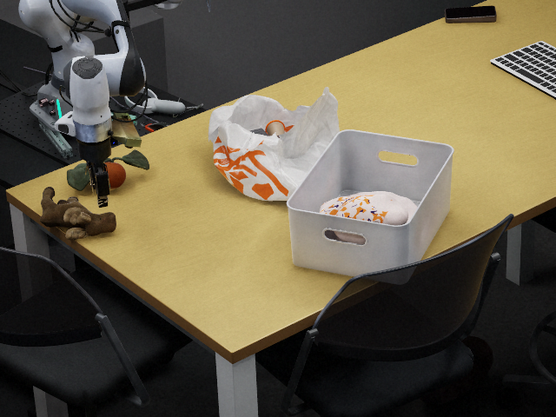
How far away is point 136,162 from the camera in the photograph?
14.902 feet

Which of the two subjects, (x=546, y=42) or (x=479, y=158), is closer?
(x=479, y=158)

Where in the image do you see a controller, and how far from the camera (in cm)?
(165, 107), 501.5 cm

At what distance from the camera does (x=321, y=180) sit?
4.317 meters

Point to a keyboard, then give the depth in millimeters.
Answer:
[531,69], 4984 millimeters

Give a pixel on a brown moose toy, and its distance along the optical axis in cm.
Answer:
(57, 214), 435.1 cm

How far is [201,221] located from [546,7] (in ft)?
4.903

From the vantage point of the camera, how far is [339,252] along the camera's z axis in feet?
13.531

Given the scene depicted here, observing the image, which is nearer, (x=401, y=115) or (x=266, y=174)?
(x=266, y=174)

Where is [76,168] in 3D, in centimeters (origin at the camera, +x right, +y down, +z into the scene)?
(-49.5, -9.7, 452.0)

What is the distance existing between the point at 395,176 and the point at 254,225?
360 millimetres

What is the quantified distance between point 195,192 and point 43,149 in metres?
0.565

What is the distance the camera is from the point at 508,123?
474.9cm

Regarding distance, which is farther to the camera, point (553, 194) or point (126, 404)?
point (126, 404)

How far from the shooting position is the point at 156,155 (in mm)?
4673

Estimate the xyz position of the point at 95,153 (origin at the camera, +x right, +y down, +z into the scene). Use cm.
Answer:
(-41.4, -12.5, 419.2)

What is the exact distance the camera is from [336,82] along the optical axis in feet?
16.360

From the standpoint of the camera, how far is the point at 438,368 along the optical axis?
4318mm

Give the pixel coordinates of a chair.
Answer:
(409,346)

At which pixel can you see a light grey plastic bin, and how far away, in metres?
[430,177], 4.380 metres

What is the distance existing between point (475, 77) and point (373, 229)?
1.062 metres

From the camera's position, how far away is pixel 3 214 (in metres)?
6.030
